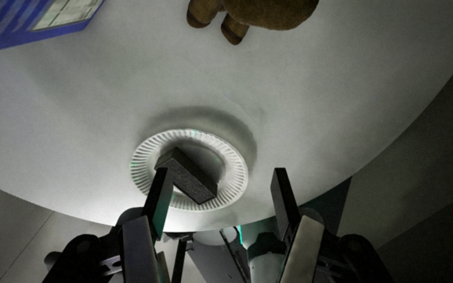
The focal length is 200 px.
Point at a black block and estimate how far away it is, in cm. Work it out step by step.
Pixel: (199, 181)
Opposite edges: (162, 155), (210, 200)
Size in the image = √((210 - 162)² + (200 - 155)²) = 66 px
Physical size ≈ 13.0 cm
Distance = focal length × physical size / size in the image = 200 × 13.0 / 66 = 39.4 cm
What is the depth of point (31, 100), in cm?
30.9
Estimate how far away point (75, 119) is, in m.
0.33
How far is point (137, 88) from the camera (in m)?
0.30
